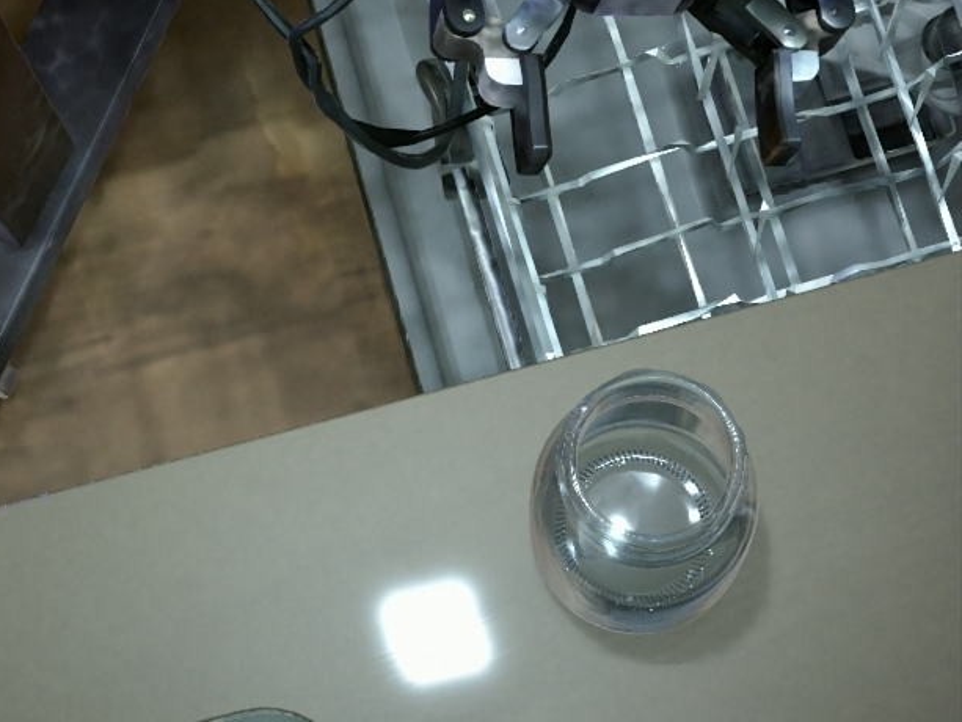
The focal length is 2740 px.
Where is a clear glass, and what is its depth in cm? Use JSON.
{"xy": [650, 540], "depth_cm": 82.3}
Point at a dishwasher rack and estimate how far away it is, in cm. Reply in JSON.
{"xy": [912, 33], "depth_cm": 138.7}
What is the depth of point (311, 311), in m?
1.955
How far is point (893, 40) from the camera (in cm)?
138.7
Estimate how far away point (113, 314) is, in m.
1.964
